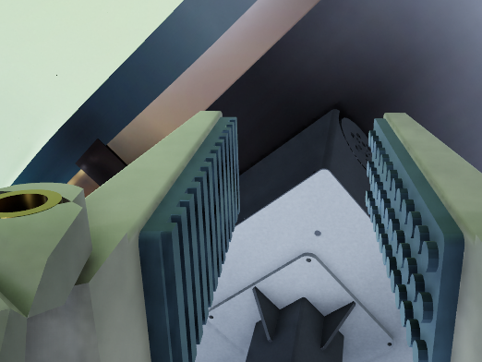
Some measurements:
Question: Along the approach axis only, how far from the fingertips to the surface at [121, 146]? Use millimeters.
Answer: Roughly 181 millimetres.

Question: My fingers need to get to the surface at [124, 52]. Left or right, up or down, forward or back, by how much each? Use millimeters.
Answer: Left by 87 millimetres; up by 6 millimetres; forward by 168 millimetres.

Question: The surface at [177, 0]: lateral and vertical shift needed to align the TCP? Use millimeters.
Answer: Left by 57 millimetres; up by 30 millimetres.

Question: What's the approach distance from the fingertips to the surface at [177, 0]? Use millimeters.
Answer: Roughly 160 millimetres.

